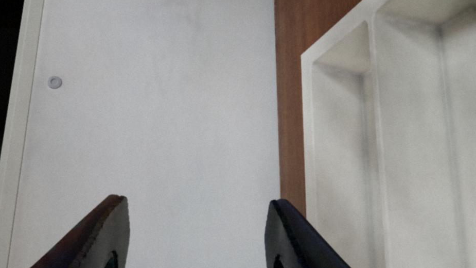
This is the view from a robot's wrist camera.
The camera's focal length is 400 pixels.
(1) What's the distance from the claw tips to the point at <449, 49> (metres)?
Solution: About 0.265 m
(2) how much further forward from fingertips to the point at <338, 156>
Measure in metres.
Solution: About 0.227 m
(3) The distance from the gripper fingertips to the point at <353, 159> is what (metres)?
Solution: About 0.305 m
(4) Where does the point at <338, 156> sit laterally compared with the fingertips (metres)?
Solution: 0.124 m to the right
